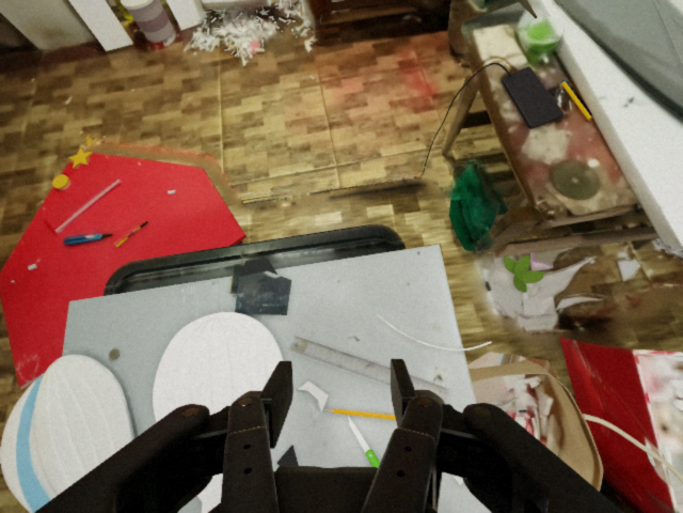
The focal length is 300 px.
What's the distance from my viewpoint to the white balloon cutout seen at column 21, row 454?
21.7 inches.
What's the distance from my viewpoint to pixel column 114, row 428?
21.6 inches.
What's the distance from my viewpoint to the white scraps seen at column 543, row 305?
41.4 inches.
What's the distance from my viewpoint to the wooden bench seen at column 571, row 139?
27.5 inches.
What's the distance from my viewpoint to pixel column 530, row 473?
3.0 inches.
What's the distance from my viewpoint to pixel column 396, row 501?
2.6 inches.
